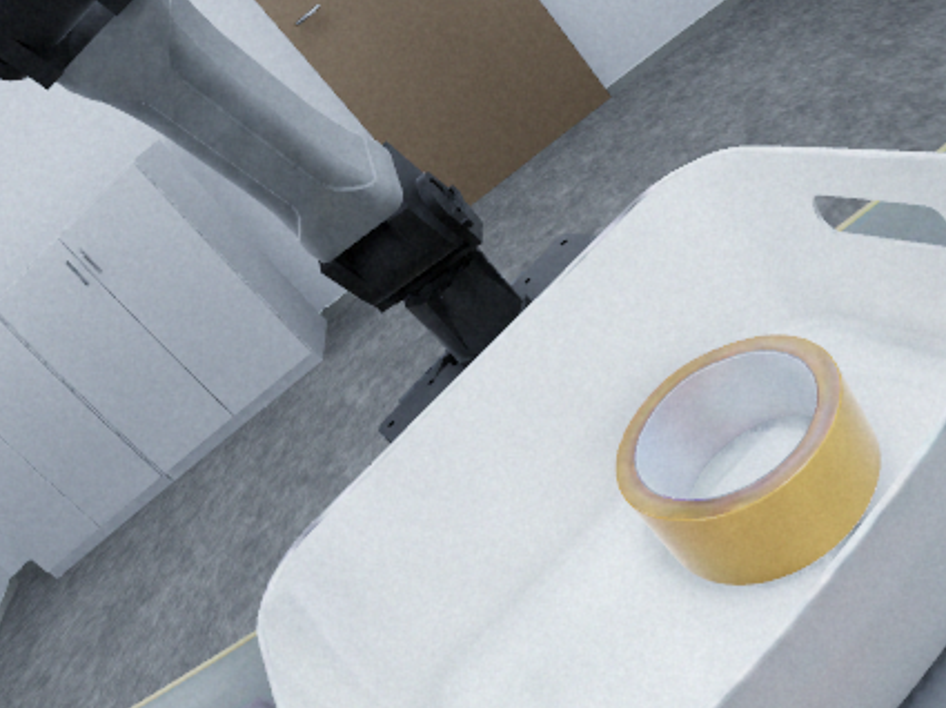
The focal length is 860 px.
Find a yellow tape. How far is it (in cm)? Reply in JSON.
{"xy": [780, 513], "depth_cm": 27.0}
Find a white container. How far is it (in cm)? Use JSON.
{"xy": [459, 620], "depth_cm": 36.2}
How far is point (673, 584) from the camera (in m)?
0.323
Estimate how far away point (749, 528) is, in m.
0.275
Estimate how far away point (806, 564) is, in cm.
28.2
